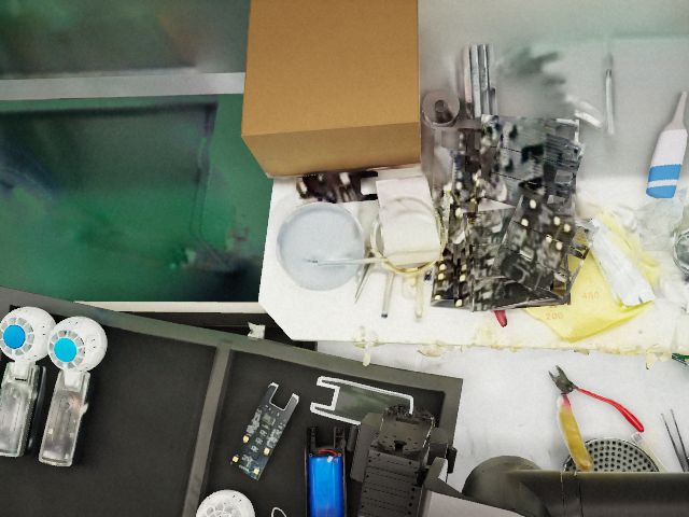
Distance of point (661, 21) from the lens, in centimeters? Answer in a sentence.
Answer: Looking through the camera, point (661, 21) is about 87.7 centimetres away.
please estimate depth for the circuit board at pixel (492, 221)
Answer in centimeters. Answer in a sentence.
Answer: Looking through the camera, the circuit board at pixel (492, 221) is about 81.3 centimetres away.
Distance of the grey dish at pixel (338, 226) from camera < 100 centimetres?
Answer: Yep
